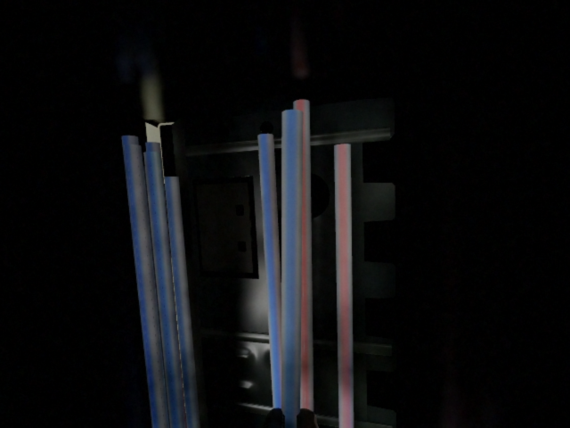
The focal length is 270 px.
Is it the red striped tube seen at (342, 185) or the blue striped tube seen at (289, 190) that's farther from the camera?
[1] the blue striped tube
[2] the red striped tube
2
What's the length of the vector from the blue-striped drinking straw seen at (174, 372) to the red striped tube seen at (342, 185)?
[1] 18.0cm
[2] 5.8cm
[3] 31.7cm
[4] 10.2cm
4
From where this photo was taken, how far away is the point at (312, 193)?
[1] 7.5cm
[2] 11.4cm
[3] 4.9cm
2
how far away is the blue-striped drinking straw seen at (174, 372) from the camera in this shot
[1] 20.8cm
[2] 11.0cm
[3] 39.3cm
2
